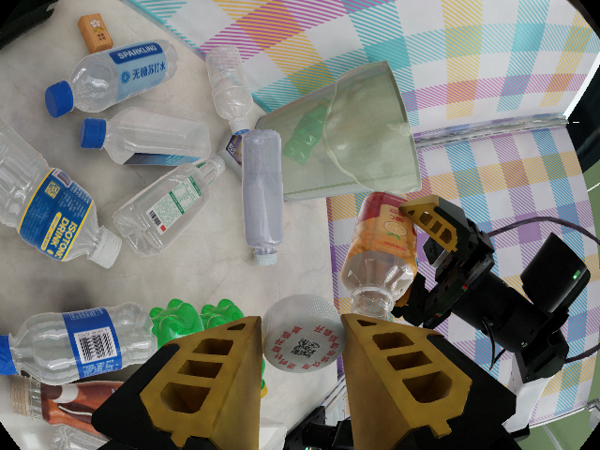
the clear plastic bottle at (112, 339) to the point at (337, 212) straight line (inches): 30.3
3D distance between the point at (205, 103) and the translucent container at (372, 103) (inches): 10.4
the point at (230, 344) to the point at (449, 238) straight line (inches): 7.3
